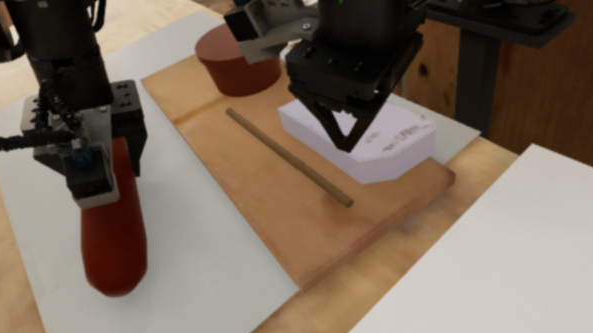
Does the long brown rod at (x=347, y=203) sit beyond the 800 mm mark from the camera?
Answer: nope
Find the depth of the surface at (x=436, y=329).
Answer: 257 mm
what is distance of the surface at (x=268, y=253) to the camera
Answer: 366 mm
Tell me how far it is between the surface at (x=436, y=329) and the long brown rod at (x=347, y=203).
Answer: 134 mm
